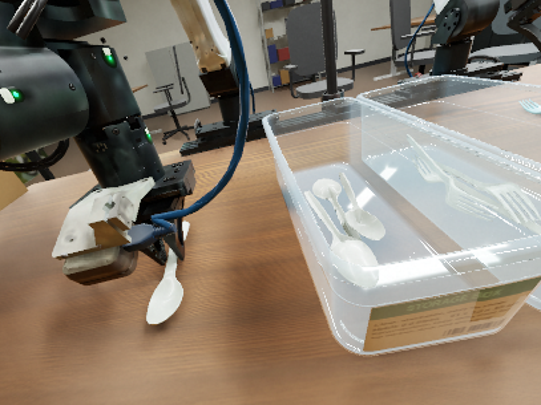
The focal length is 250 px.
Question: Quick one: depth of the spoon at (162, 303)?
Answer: 22.7cm.

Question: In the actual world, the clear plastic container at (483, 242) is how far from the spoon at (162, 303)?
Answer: 26.7cm.

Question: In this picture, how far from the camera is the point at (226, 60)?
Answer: 46.8cm.

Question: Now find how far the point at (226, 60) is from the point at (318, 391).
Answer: 51.0cm.

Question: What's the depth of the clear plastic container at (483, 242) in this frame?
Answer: 18.8cm.

